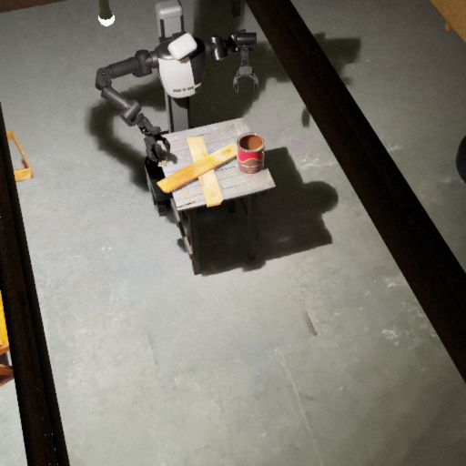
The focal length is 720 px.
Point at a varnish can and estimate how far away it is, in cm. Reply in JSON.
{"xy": [248, 153], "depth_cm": 423.8}
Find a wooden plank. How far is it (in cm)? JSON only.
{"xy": [178, 177], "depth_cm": 431.0}
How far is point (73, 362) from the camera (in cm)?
450.5
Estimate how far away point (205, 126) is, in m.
4.63
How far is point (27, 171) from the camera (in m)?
5.39
